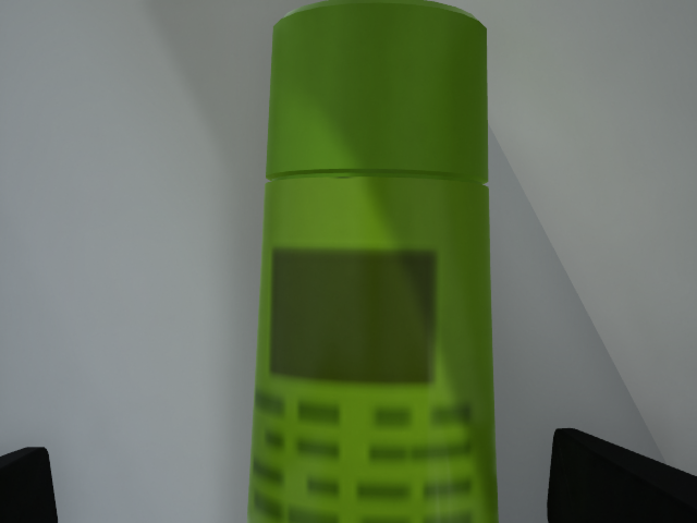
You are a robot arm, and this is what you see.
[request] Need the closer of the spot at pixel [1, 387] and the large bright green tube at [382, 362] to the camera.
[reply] the large bright green tube at [382, 362]
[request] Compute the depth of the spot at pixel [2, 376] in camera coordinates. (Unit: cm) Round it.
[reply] approx. 12 centimeters
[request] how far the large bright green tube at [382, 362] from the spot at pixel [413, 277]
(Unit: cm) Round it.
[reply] approx. 1 centimeter
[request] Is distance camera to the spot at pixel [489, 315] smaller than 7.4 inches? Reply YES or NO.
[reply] YES
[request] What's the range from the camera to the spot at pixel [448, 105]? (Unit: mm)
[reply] approx. 97 millimeters
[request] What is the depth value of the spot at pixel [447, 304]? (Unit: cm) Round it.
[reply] approx. 10 centimeters
